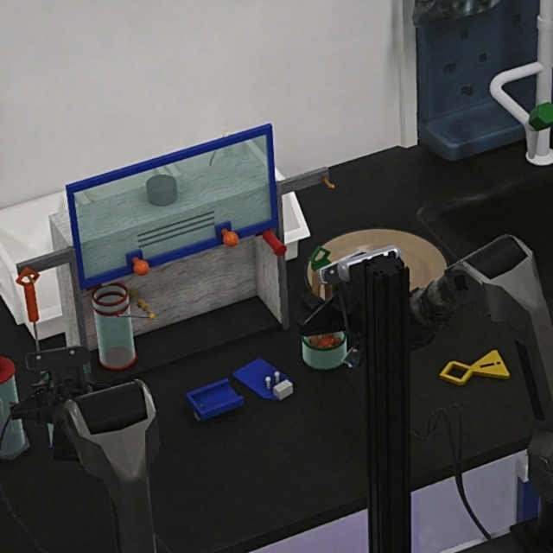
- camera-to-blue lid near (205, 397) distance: 3.0m
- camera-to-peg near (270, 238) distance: 3.0m
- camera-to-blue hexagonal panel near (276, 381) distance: 3.0m
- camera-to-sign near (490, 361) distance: 3.0m
